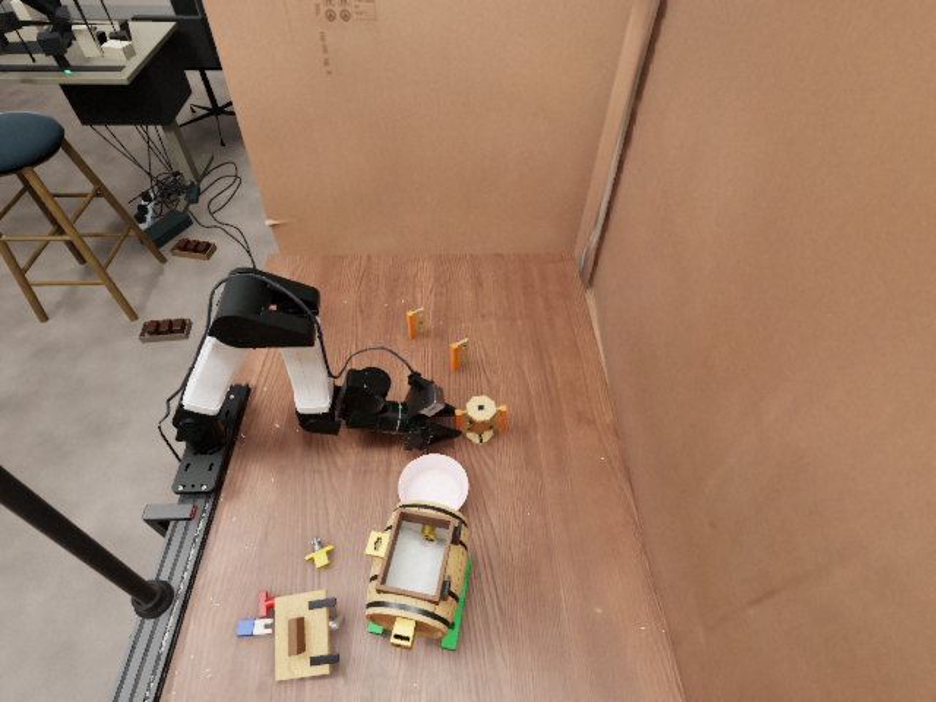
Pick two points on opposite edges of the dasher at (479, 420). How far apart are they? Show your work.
Physical size ≈ 9.6 cm
Endpoints: (455, 420), (505, 420)
Size in pixels = 505 − 455 = 50 px
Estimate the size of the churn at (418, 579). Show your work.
Physical size ≈ 18.7 cm
Endpoints: (418, 500), (418, 637)
Size in pixels = 637 − 500 = 137 px
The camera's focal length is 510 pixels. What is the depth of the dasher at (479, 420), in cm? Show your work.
Distance = focal length × physical size ÷ size in pixels = 510 × 9.6 ÷ 50 = 97.9 cm
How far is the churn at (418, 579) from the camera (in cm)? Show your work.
Distance = focal length × physical size ÷ size in pixels = 510 × 18.7 ÷ 137 = 69.6 cm
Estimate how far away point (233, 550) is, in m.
0.85
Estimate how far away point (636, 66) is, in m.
0.90
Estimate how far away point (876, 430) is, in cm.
40.2
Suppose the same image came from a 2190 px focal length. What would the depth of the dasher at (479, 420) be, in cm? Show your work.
Distance = focal length × physical size ÷ size in pixels = 2190 × 9.6 ÷ 50 = 420.5 cm
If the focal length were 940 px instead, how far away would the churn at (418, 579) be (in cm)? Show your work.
Distance = focal length × physical size ÷ size in pixels = 940 × 18.7 ÷ 137 = 128.3 cm
